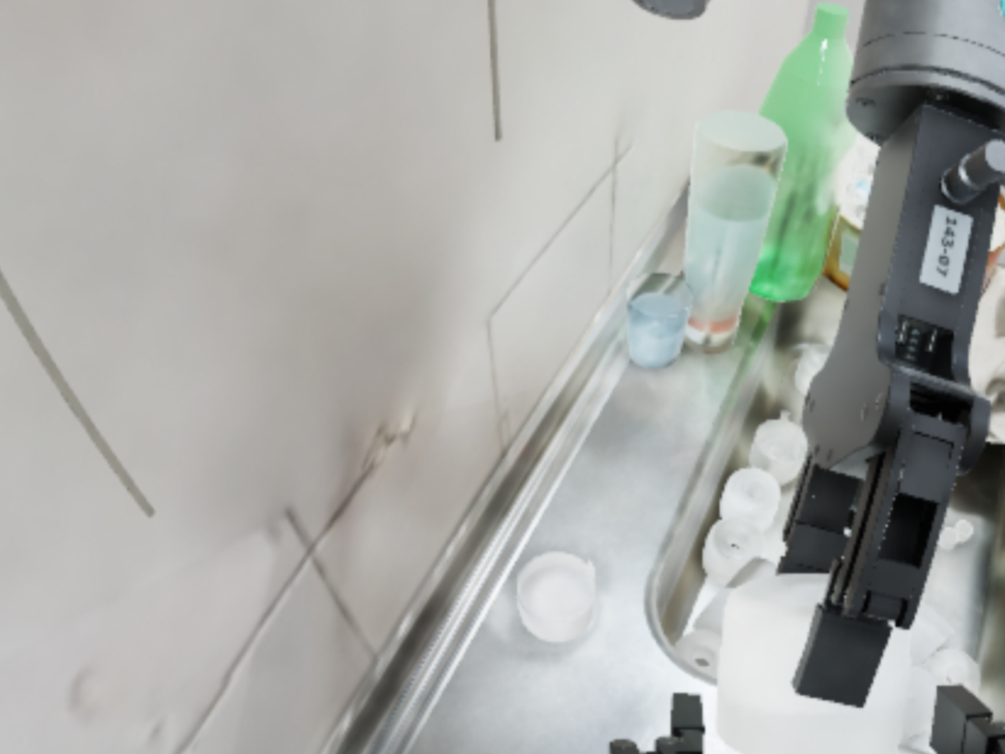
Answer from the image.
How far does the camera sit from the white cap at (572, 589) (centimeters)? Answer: ~52.2 centimeters.
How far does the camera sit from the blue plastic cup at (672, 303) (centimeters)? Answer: ~67.7 centimeters.
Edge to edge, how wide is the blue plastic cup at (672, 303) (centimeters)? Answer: ~5.2 centimeters.
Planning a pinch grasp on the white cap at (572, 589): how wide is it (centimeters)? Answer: ~5.3 centimeters.
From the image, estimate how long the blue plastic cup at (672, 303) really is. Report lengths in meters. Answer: ~0.084 meters.
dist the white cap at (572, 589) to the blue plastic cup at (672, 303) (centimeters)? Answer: ~28.8 centimeters.
